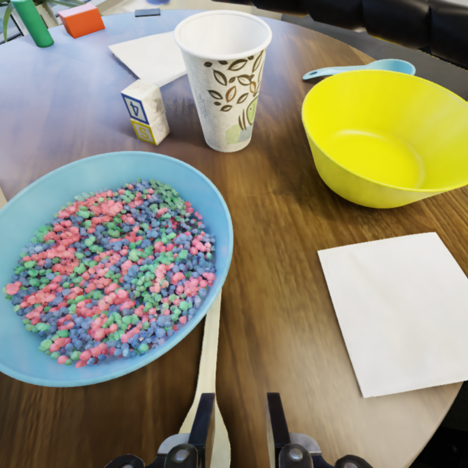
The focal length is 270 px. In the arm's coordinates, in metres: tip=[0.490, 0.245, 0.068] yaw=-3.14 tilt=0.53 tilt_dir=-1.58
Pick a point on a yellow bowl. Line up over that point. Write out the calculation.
Yellow bowl: pixel (393, 158)
Going straight down, the gripper lands at: (241, 405)
Gap right in the picture ≈ 0.178 m
Gap up in the picture ≈ 0.244 m
Picture right, in the arm's axes = (cos(yaw), sin(yaw)) = (cos(-3.14), sin(-3.14)) = (-1.000, -0.002)
Picture up, in the arm's axes = (-sin(yaw), cos(yaw)) = (0.002, -1.000)
Move = gap right × picture right + gap up × picture up = 0.178 × (-1.000, -0.002) + 0.244 × (0.002, -1.000) = (-0.178, -0.244) m
Target = tip + move = (0.490, 0.245) + (-0.178, -0.244) = (0.312, 0.001) m
Length of the move = √((-0.178)² + (-0.244)²) = 0.302 m
Lined up before moving (within 0.02 m)? 0.302 ≥ 0.02, so no
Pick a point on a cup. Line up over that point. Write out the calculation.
Cup: pixel (208, 48)
Going straight down, the gripper lands at: (241, 405)
Gap right in the picture ≈ -0.035 m
Gap up in the picture ≈ 0.320 m
Picture right, in the arm's axes = (cos(yaw), sin(yaw)) = (cos(-3.14), sin(-3.14)) = (-1.000, -0.002)
Picture up, in the arm's axes = (-sin(yaw), cos(yaw)) = (0.002, -1.000)
Move = gap right × picture right + gap up × picture up = -0.035 × (-1.000, -0.002) + 0.320 × (0.002, -1.000) = (0.036, -0.320) m
Target = tip + move = (0.490, 0.245) + (0.036, -0.320) = (0.526, -0.075) m
Length of the move = √(0.036² + (-0.320)²) = 0.322 m
Lined up before moving (within 0.02 m)? 0.322 ≥ 0.02, so no
